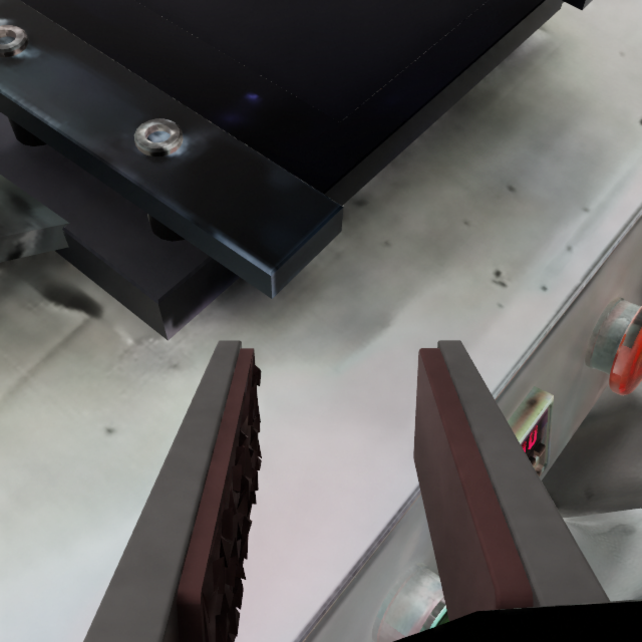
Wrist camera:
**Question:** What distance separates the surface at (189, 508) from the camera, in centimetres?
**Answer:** Depth: 7.3 cm.

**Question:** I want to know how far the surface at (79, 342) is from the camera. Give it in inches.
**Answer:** That's 9.4 in.

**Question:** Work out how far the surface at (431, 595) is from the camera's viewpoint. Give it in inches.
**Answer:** 9.1 in.

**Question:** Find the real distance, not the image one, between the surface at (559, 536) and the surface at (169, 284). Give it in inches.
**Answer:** 6.8 in

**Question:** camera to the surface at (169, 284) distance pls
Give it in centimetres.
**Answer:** It's roughly 22.6 cm from the lens.

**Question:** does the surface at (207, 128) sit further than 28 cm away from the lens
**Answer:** no

